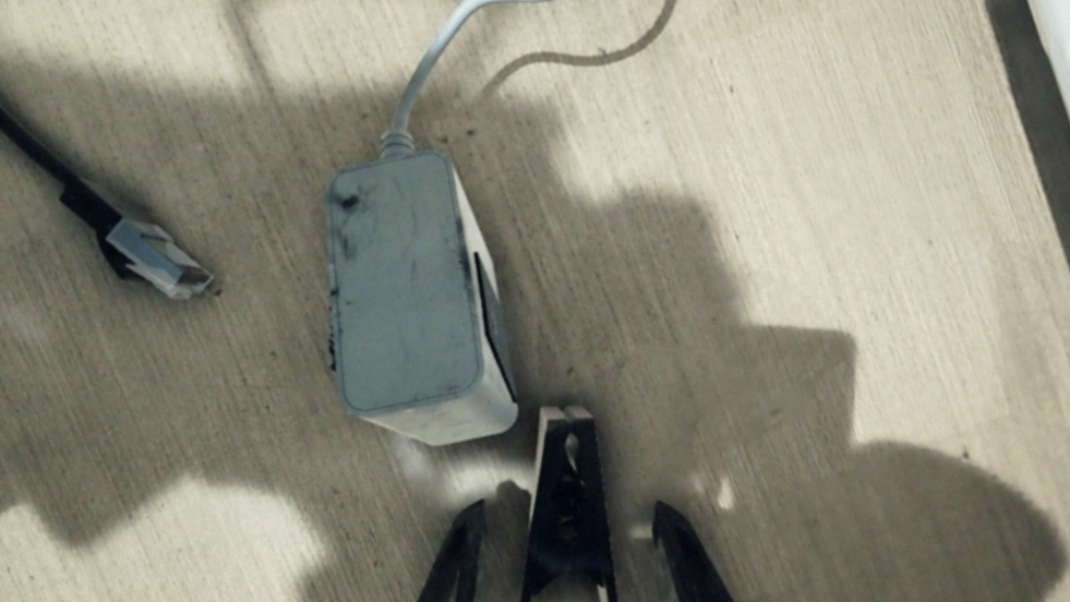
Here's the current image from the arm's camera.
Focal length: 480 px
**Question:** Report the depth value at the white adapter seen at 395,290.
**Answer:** 9.2 centimetres

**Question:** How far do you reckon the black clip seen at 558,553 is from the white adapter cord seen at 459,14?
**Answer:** 13.4 centimetres

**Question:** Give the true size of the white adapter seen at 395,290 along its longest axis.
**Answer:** 7.1 centimetres

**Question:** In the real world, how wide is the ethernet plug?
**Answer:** 1.7 centimetres

